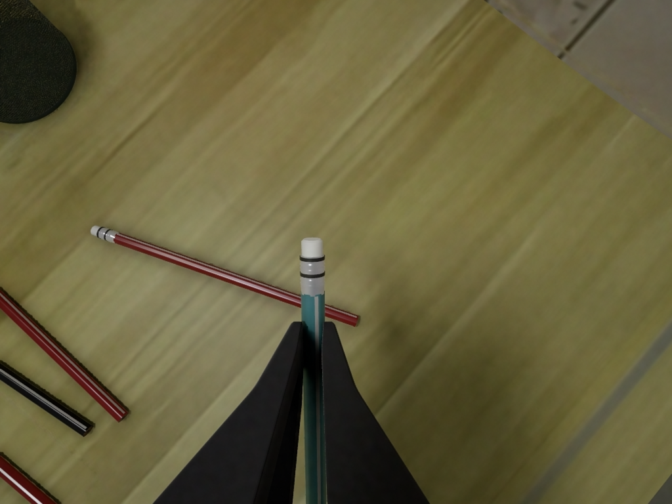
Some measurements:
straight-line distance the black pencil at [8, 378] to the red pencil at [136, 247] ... 11.1 centimeters
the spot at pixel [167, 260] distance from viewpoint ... 25.0 centimeters
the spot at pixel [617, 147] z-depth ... 26.4 centimeters
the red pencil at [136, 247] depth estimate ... 25.0 centimeters
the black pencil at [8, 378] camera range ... 24.0 centimeters
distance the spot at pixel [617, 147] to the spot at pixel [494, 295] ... 13.5 centimeters
